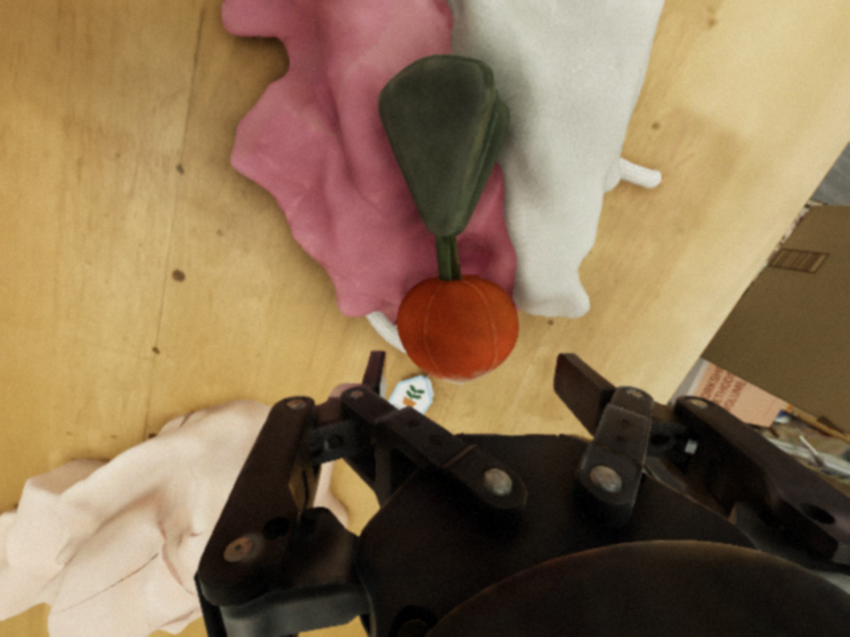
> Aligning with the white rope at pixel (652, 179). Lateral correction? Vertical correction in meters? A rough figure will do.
0.15 to the right, 0.10 up
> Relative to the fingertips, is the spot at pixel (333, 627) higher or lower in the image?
lower
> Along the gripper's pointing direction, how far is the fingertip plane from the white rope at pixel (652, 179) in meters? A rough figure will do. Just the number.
0.09
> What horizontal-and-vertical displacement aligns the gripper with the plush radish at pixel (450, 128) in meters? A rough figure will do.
0.01 to the left, 0.11 up
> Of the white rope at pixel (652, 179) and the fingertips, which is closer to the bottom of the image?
the fingertips
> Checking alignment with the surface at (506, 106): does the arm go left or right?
right
